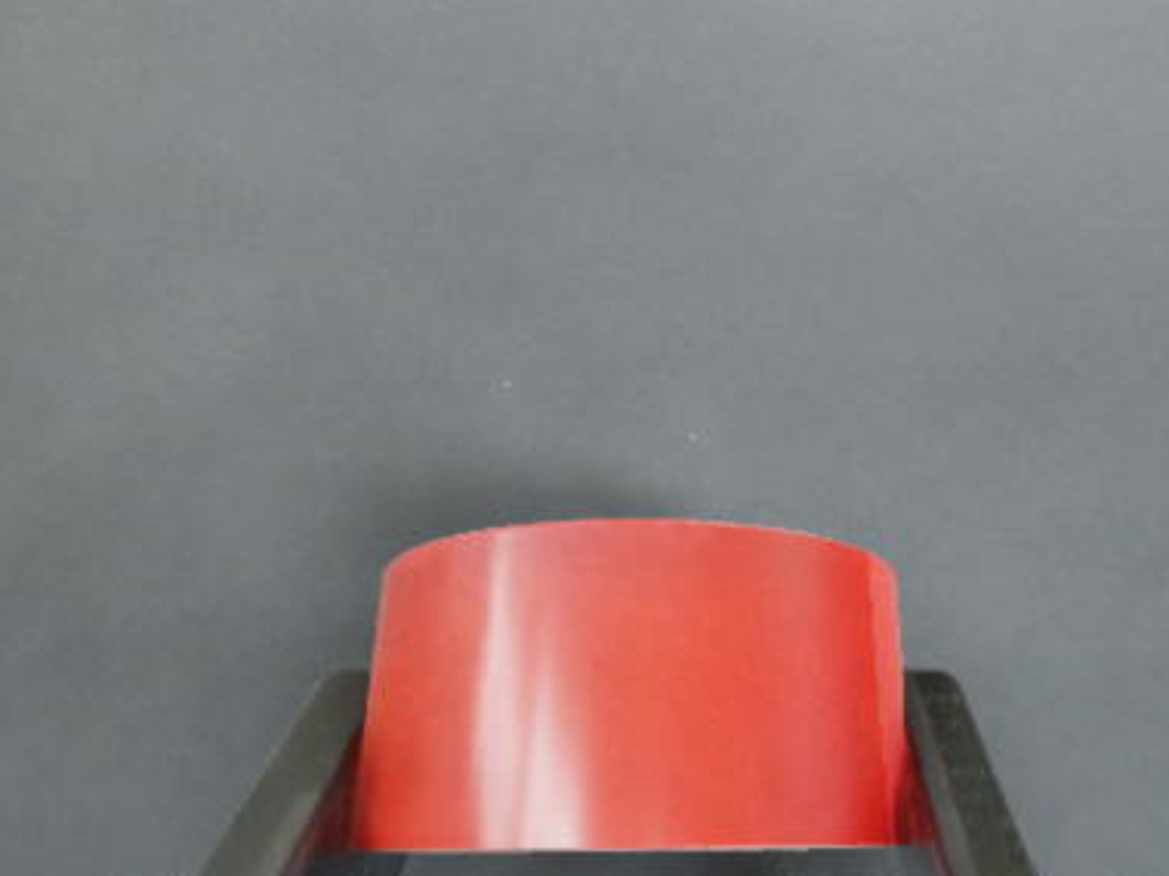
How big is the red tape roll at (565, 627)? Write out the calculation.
Real size ≈ 4.6 cm
Edges: (370, 684), (903, 684)
Apparent size = 903 − 370 = 533 px
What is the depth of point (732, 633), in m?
0.083
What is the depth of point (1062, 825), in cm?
13.3
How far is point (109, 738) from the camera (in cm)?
13.7
